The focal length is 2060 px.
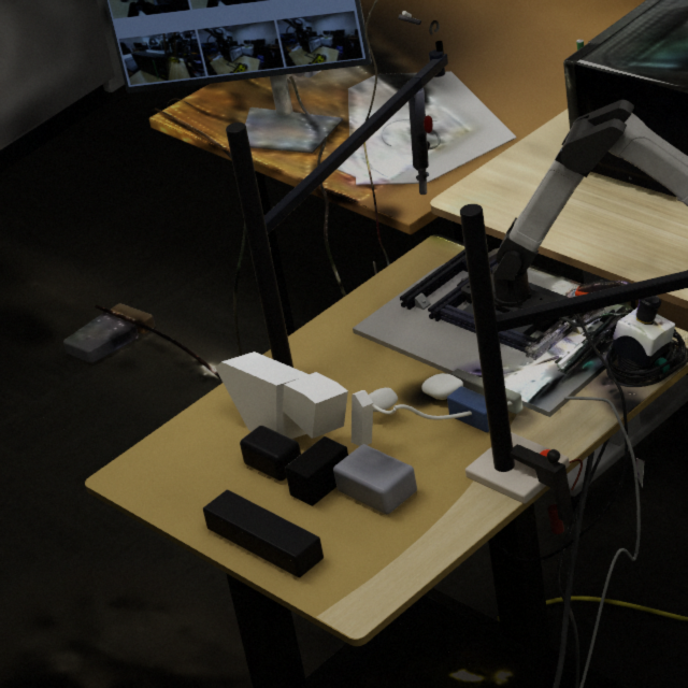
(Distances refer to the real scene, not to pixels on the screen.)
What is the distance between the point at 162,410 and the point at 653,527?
51.84 inches

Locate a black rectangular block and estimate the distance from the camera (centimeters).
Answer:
[323,456], 343.0 centimeters

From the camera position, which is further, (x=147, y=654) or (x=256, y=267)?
(x=147, y=654)

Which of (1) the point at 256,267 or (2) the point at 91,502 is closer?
(1) the point at 256,267

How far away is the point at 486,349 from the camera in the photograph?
3254 millimetres

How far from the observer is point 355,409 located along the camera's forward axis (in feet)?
11.432

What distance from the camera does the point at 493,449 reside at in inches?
132.86

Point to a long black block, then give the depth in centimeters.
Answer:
[276, 536], 330.2 centimeters

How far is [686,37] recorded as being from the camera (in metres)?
3.991

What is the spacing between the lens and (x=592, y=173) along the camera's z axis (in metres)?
4.127

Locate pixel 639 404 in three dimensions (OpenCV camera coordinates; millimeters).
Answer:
(503, 104, 3517)

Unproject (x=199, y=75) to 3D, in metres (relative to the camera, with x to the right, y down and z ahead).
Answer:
(-0.325, -0.603, 4.639)

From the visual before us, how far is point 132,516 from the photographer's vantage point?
3.491m

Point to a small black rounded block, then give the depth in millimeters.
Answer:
[258,447], 3488 millimeters

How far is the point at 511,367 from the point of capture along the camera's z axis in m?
3.639

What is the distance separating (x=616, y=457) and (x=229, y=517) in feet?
4.823

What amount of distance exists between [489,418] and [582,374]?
1.035ft

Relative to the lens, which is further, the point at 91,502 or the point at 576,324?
the point at 91,502

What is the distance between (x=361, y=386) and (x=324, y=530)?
389mm

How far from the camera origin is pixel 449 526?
3333 mm
